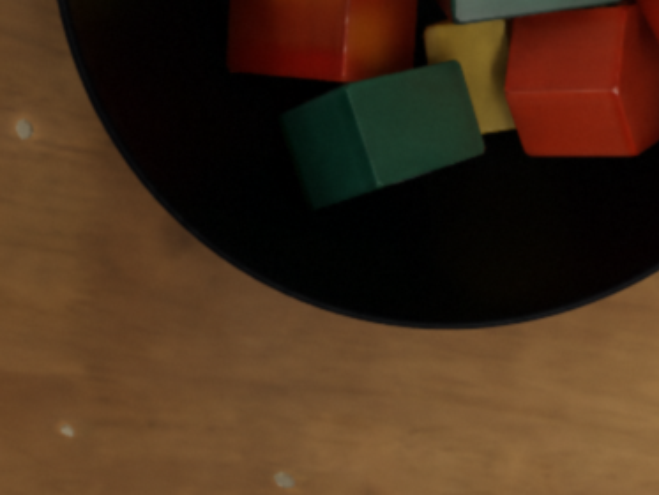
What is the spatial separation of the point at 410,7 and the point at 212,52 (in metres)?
0.05

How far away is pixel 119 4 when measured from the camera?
329 millimetres

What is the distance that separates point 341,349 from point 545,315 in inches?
3.42

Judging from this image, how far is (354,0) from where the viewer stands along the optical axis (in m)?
0.32

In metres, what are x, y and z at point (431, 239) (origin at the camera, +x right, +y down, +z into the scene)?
(0.025, -0.002, 0.357)

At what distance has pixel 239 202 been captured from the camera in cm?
33.9

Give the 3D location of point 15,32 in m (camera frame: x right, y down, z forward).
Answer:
(-0.078, -0.053, 0.366)

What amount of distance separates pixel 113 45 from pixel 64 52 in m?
0.05

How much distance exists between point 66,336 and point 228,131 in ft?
0.27

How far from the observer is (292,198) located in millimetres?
353

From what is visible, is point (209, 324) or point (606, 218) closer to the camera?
point (606, 218)

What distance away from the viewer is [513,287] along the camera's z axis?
0.34 m

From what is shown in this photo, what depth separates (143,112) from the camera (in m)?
0.33

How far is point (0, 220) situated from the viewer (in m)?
0.38

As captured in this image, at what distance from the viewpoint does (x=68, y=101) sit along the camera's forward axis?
373 millimetres
